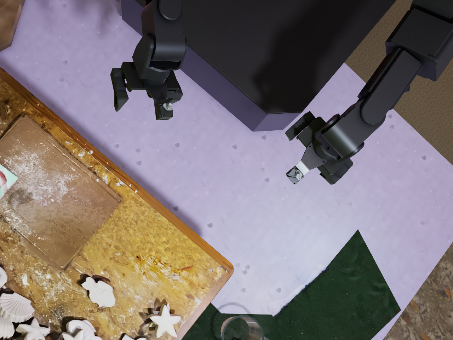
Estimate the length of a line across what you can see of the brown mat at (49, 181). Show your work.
Physical size ~ 19.9 cm
Endpoints: (11, 226), (73, 155)
Apparent size = sqrt((73 - 11)**2 + (226 - 155)**2) = 94 px
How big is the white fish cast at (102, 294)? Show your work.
Physical size ~ 7.8 cm
Endpoints: (84, 281), (114, 303)
Apparent size = sqrt((114 - 84)**2 + (303 - 281)**2) = 37 px
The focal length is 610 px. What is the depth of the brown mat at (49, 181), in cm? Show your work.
Distance from the camera = focal length * physical size / apparent size = 610 * 19.9 / 94 = 129.1 cm
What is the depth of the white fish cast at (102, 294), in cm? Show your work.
Distance from the camera = focal length * physical size / apparent size = 610 * 7.8 / 37 = 128.6 cm
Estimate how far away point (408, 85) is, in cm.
109.8
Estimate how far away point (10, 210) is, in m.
1.302
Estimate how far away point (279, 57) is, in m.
1.527
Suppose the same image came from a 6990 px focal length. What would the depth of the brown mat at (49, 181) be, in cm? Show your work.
Distance from the camera = focal length * physical size / apparent size = 6990 * 19.9 / 94 = 1479.8 cm
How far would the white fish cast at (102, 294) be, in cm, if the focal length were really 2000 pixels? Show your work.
Distance from the camera = focal length * physical size / apparent size = 2000 * 7.8 / 37 = 421.6 cm
